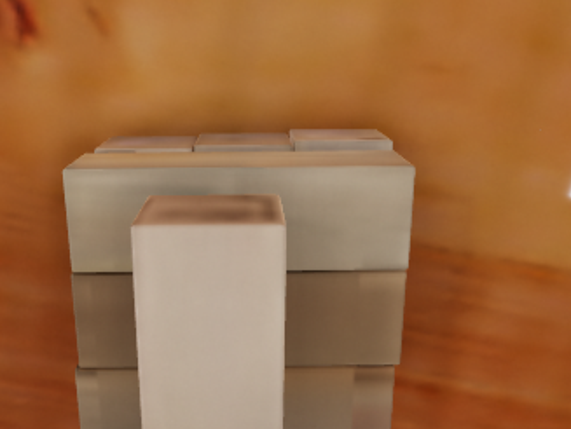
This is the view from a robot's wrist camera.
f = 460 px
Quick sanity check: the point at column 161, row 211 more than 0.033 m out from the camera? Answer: yep
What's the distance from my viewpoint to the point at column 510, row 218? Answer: approximately 0.140 m
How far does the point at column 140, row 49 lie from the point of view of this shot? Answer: approximately 0.112 m
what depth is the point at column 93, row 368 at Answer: approximately 0.113 m
